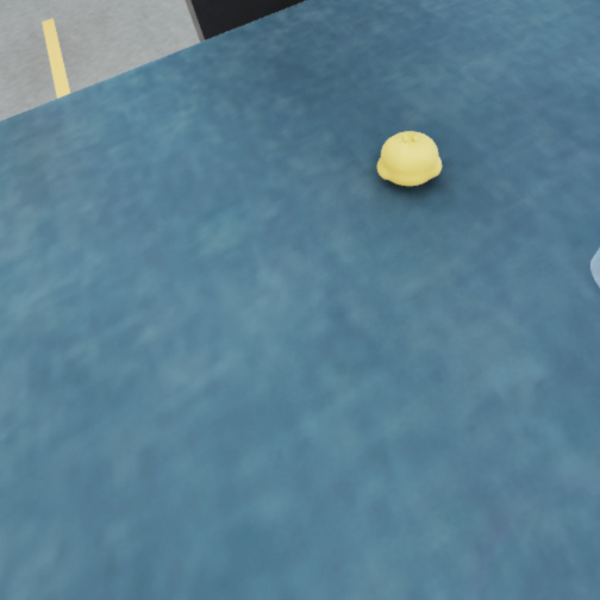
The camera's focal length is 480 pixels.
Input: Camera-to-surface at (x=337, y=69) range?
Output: roughly 31.8 centimetres
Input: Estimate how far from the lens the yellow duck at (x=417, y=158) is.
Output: roughly 24.2 centimetres
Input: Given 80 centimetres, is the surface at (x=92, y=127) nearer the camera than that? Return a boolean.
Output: true
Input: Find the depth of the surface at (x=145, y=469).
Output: roughly 22.6 centimetres
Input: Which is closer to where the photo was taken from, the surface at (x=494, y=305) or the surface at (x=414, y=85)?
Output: the surface at (x=494, y=305)
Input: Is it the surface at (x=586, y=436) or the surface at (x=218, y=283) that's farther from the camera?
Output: the surface at (x=218, y=283)
